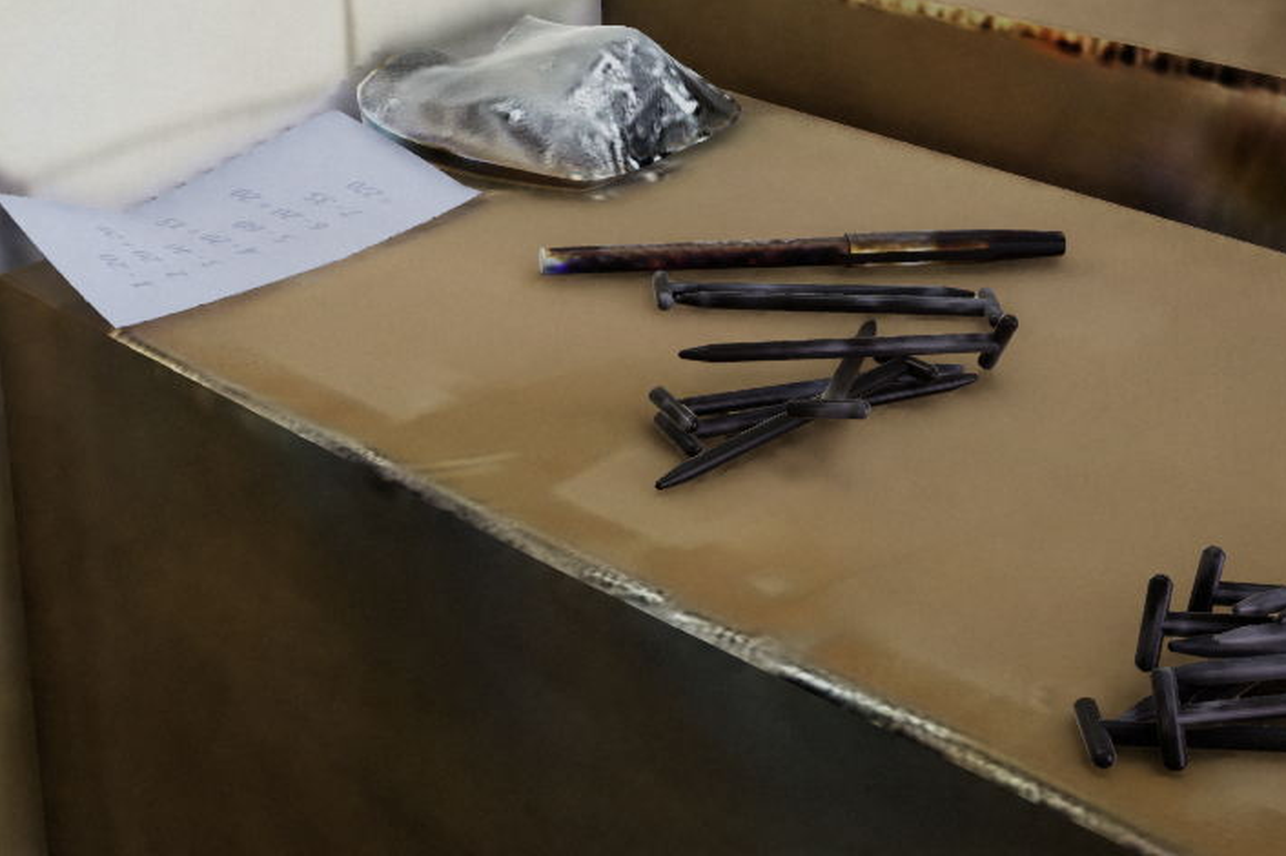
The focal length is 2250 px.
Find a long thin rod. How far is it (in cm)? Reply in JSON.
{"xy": [829, 250], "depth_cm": 64.3}
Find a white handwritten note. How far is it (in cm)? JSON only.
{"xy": [250, 241], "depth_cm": 65.9}
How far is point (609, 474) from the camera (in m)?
0.54
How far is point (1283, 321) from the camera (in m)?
0.62
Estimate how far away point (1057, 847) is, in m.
0.42
